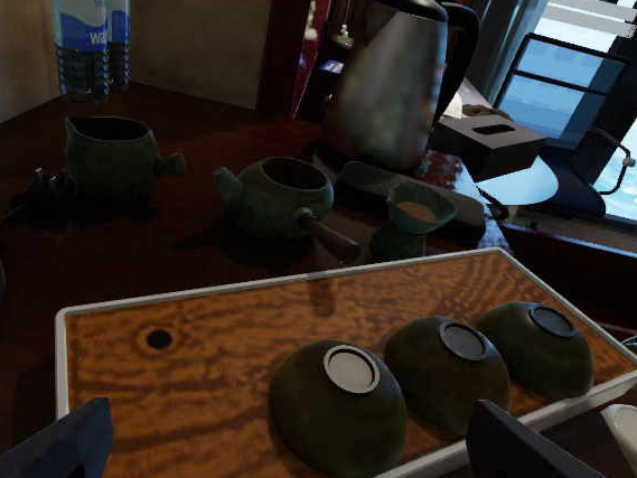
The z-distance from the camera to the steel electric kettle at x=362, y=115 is 55.5 centimeters.
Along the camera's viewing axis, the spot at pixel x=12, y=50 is 47.0 centimeters out.
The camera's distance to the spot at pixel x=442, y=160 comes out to 70.0 centimeters.
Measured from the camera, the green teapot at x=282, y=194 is 37.9 centimeters away.
